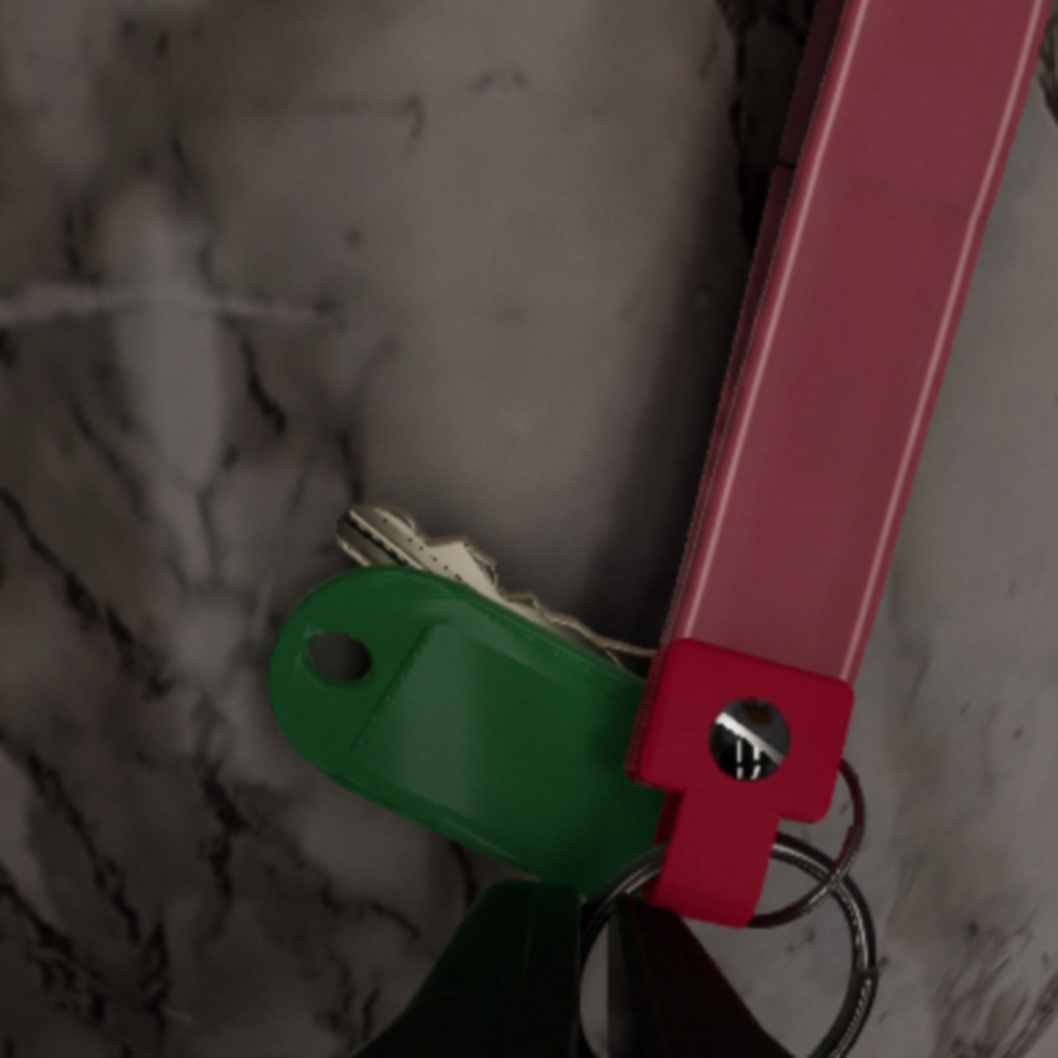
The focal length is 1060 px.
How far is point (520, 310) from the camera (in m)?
0.09
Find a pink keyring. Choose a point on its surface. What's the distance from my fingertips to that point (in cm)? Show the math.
Where the fingertips would meet: at (584, 1057), depth: about 8.0 cm
Pink keyring: at (821, 498), depth: about 8.8 cm
Ahead = object depth - fingertip depth = 8.8 - 8.0 = 0.8 cm
Right of the fingertips: about 2.0 cm
Down from the fingertips: about -5.0 cm
Distance = sqrt(ahead^2 + right^2 + down^2) = sqrt(0.8^2 + 2.0^2 + (-5.0)^2) = 5.4 cm
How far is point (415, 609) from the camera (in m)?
0.09
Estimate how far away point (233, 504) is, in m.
0.09
